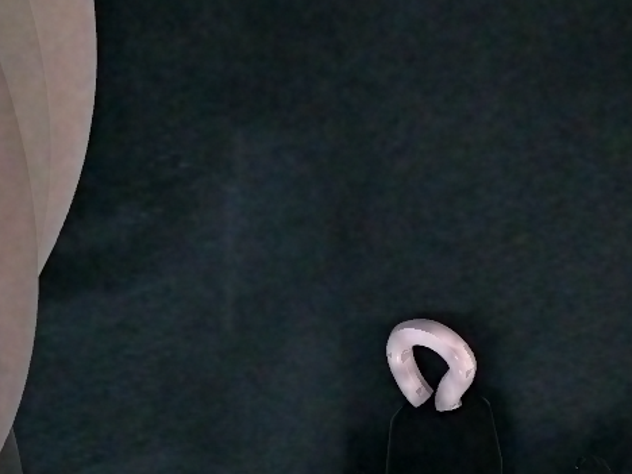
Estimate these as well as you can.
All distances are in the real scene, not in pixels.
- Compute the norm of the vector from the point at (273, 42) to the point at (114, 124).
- 0.022 m
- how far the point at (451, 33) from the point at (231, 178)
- 0.033 m
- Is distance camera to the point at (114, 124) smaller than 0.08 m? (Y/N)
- N
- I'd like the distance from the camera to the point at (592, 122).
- 0.117 m
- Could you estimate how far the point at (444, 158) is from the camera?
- 0.121 m
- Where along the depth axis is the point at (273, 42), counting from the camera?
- 0.116 m
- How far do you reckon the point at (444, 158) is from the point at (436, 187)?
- 0.004 m
